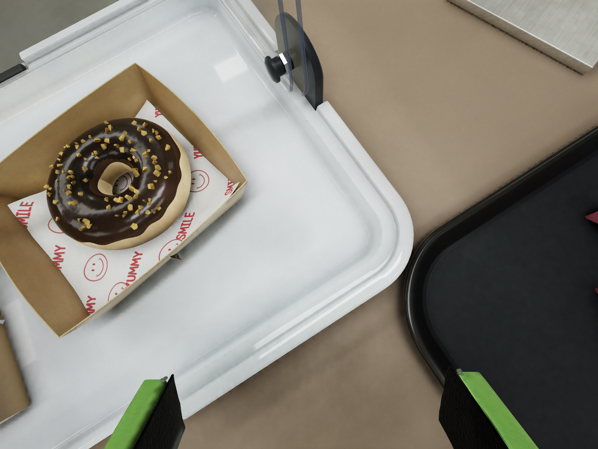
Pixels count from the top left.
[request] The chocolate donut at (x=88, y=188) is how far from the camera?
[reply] 18.5 cm
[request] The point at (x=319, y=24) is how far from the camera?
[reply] 24.7 cm
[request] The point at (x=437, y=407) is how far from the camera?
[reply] 17.4 cm
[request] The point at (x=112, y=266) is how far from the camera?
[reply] 18.7 cm
